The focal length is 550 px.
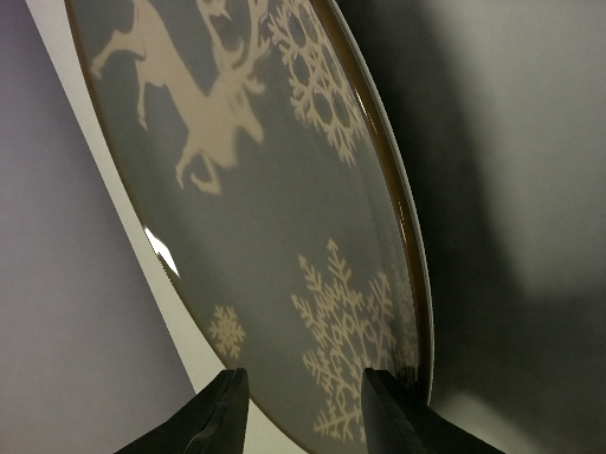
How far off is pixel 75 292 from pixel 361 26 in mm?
466

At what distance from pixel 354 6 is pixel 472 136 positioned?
3.8 centimetres

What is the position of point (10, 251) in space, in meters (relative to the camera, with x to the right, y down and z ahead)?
(-0.258, 0.021, 0.481)

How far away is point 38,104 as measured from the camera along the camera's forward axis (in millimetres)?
482

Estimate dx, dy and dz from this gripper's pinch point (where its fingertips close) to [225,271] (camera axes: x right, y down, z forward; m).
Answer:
(-0.036, -0.015, 0.107)

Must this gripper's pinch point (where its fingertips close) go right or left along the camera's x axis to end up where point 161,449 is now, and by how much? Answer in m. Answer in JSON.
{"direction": "left", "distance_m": 0.024}

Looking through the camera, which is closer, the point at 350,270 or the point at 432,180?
the point at 432,180

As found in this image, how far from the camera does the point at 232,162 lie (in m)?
0.191

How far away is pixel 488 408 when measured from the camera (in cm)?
13.4

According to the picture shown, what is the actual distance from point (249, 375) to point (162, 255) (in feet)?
0.259

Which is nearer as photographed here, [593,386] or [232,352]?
[593,386]

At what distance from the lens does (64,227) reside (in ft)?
1.643

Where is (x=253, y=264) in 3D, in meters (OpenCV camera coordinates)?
(-0.019, 0.015, 0.214)

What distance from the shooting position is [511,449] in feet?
0.436

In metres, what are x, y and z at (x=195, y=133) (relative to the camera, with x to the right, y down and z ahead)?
(-0.041, -0.036, 0.208)

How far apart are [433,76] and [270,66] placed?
5.1 cm

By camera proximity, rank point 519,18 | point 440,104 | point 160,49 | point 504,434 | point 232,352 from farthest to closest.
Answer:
point 232,352 > point 160,49 > point 504,434 > point 440,104 > point 519,18

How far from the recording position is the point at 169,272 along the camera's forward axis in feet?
0.919

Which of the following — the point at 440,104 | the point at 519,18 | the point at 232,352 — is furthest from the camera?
the point at 232,352

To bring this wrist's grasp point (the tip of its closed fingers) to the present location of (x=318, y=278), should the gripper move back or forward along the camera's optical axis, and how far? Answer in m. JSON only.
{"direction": "forward", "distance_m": 0.031}

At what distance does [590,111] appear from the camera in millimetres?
81

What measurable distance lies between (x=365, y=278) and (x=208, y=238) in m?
0.119

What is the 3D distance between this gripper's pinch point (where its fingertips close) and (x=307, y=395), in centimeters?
7.5

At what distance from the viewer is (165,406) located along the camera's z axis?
1.839ft

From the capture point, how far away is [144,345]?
0.546m

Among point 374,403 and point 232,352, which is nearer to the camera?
point 374,403

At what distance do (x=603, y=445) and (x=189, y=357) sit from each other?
0.395m
